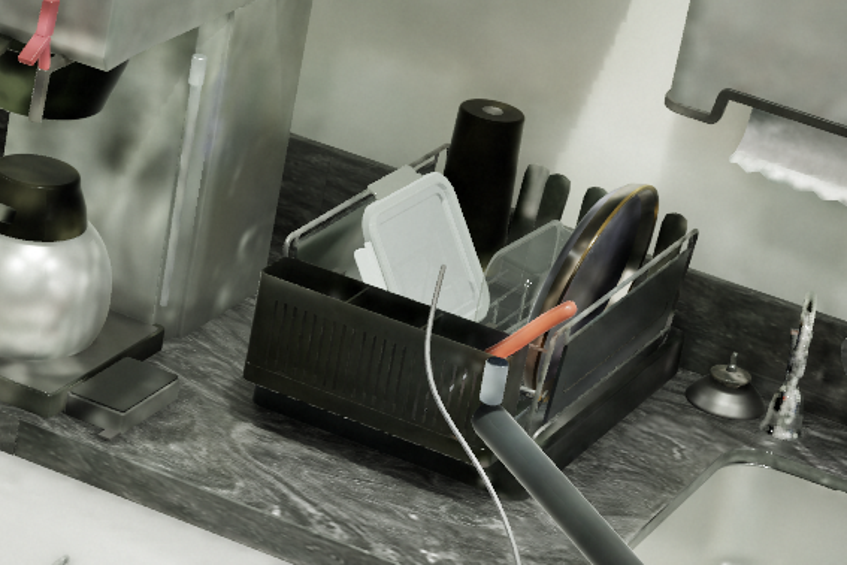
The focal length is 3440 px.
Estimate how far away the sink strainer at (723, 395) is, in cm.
350.3
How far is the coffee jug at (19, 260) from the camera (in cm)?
322.1
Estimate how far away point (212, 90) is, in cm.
325.3
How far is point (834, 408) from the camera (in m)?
3.433
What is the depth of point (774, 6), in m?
3.161
